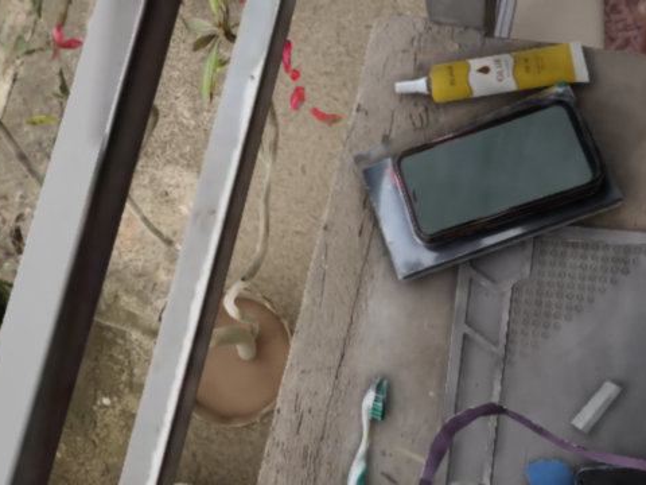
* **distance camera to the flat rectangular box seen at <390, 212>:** 0.47 m
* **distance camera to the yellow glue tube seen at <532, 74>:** 0.46 m
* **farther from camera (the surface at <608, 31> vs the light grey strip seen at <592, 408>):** the surface at <608, 31>
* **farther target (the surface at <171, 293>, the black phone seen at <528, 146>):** the black phone seen at <528, 146>
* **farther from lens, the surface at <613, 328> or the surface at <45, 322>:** the surface at <613, 328>
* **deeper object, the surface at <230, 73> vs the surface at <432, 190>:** the surface at <432, 190>
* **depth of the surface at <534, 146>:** 0.44 m
